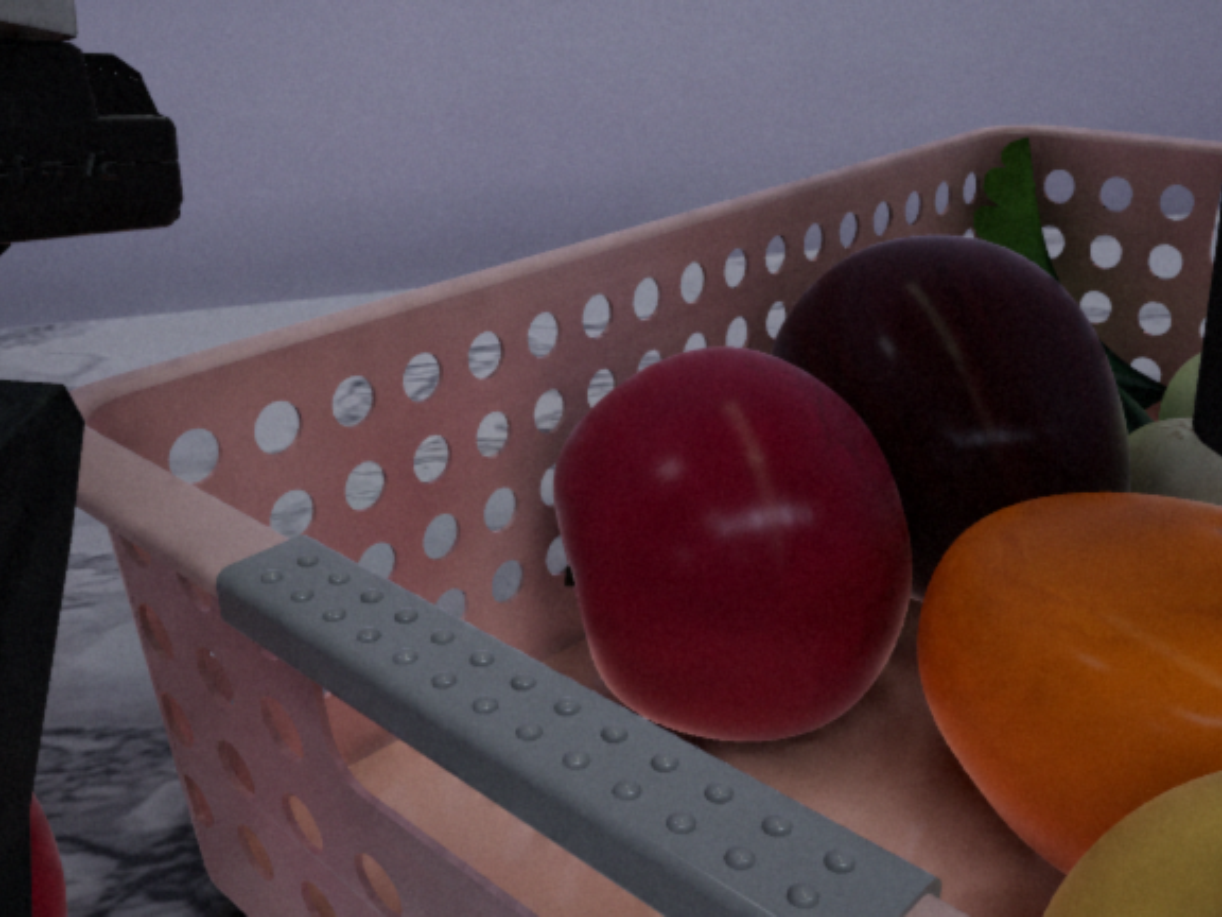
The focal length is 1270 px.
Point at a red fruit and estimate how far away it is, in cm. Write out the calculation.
Location: (690, 533)
Edge pixels: (662, 359), (805, 732)
Apparent size = √((805 - 662)² + (732 - 359)²) = 399 px
Physical size ≈ 7.0 cm
Distance from the camera = focal length × physical size / apparent size = 1270 × 7.0 / 399 = 22.3 cm
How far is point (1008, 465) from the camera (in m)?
0.241
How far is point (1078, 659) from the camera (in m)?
0.172
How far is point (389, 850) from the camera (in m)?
0.149
